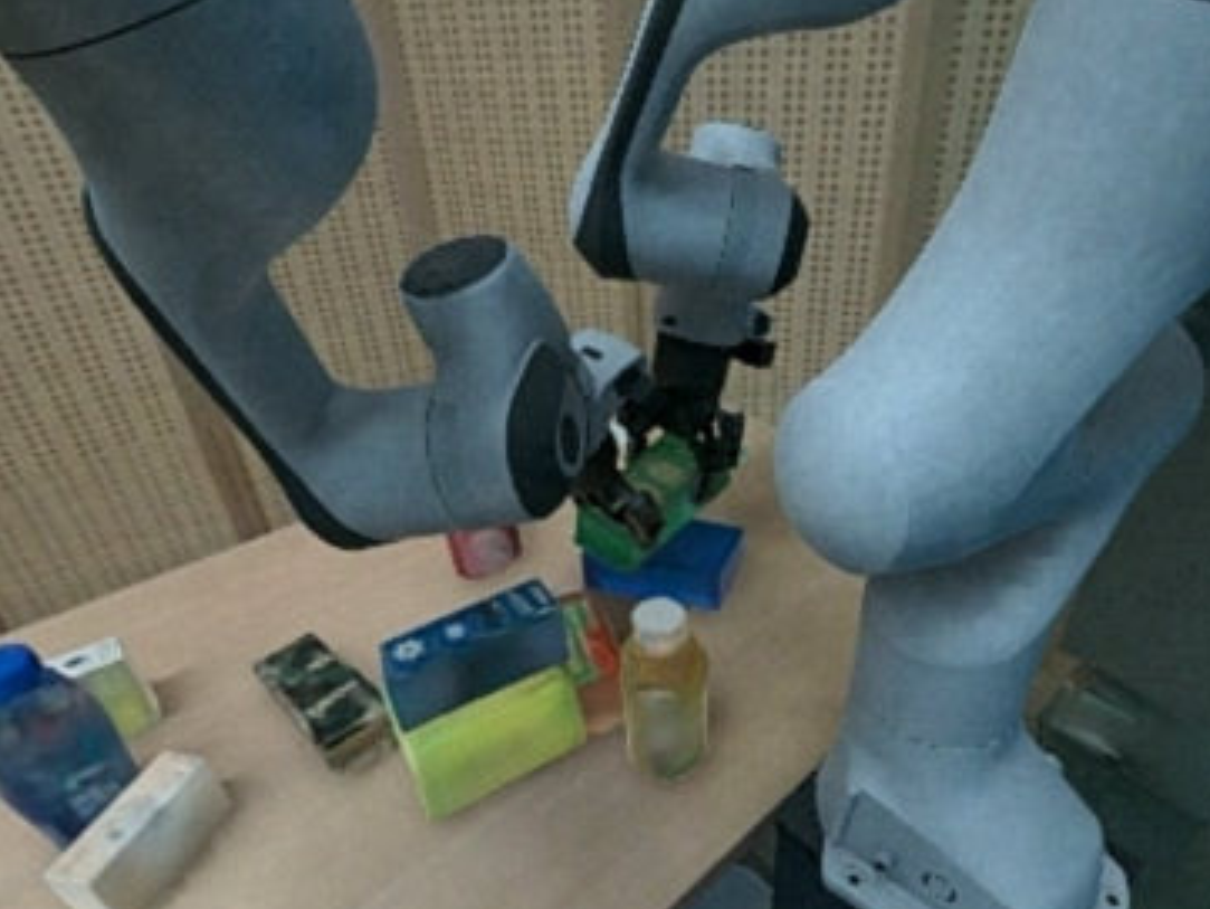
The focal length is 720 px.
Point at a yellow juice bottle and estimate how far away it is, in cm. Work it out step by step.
Position in the image: (655, 699)
Edges: (624, 706), (706, 706)
Size in the image = 706 − 624 = 82 px
True size ≈ 6.5 cm
Distance = focal length × true size ÷ size in the image = 720 × 6.5 ÷ 82 = 57.1 cm
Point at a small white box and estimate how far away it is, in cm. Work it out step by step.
Position in the image: (165, 826)
Edges: (110, 808), (177, 872)
Size in the image = √((177 − 110)² + (872 − 808)²) = 93 px
True size ≈ 6.7 cm
Distance = focal length × true size ÷ size in the image = 720 × 6.7 ÷ 93 = 51.9 cm
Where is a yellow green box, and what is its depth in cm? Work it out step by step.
Position in the image: (491, 732)
Edges: (405, 751), (572, 686)
Size in the image = √((572 − 405)² + (751 − 686)²) = 179 px
True size ≈ 13.1 cm
Distance = focal length × true size ÷ size in the image = 720 × 13.1 ÷ 179 = 52.7 cm
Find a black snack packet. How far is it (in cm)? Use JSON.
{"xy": [316, 682], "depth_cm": 65.8}
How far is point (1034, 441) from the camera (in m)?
0.295
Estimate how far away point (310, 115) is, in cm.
24.8
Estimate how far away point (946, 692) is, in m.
0.416
